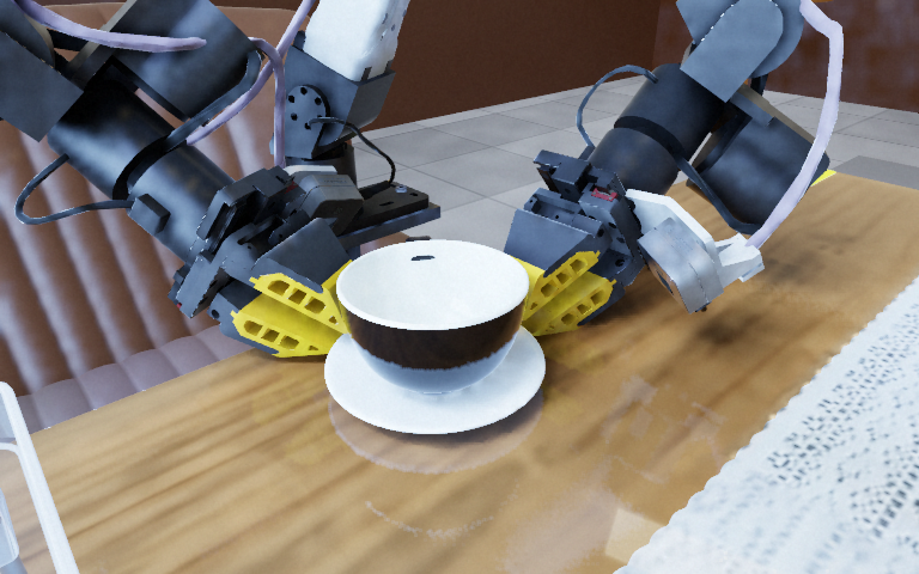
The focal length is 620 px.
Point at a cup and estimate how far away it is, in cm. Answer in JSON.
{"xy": [428, 319], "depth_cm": 39.1}
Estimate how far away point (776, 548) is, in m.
0.27
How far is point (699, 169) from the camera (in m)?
0.43
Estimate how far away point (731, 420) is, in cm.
34.0
